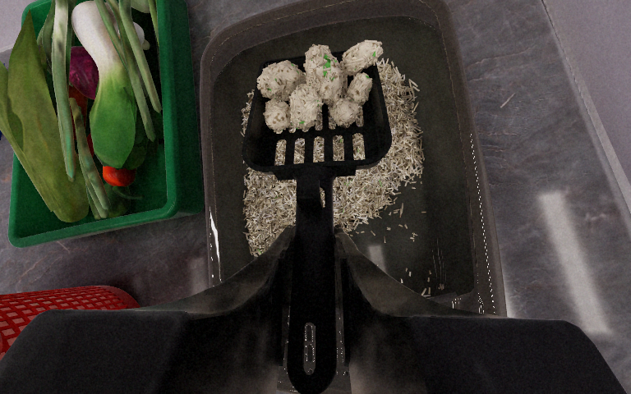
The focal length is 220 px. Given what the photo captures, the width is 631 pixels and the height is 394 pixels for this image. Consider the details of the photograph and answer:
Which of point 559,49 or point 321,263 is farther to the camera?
point 559,49

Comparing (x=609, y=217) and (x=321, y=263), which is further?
(x=609, y=217)

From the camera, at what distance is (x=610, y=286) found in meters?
0.22

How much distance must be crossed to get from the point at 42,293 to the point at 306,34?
0.41 m

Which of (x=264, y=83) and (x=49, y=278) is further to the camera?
(x=49, y=278)

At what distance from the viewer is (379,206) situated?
0.874ft

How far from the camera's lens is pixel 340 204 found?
10.46 inches

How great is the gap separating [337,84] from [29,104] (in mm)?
378

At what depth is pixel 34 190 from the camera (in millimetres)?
310

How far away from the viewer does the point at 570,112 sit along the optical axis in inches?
9.74

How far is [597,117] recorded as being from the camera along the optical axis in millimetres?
273

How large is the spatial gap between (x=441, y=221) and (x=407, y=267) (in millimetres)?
64

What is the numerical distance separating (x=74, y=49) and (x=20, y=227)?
245mm

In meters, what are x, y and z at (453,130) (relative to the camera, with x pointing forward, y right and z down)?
(0.228, 0.141, -0.069)

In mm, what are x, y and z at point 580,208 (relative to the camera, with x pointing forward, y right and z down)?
(234, 278, 12)

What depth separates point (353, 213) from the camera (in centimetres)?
26.6

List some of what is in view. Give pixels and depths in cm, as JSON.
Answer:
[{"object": "black litter scoop", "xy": [314, 277], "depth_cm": 11.2}, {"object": "green long beans", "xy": [61, 29], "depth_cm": 25.6}]

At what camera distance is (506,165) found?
0.25 m
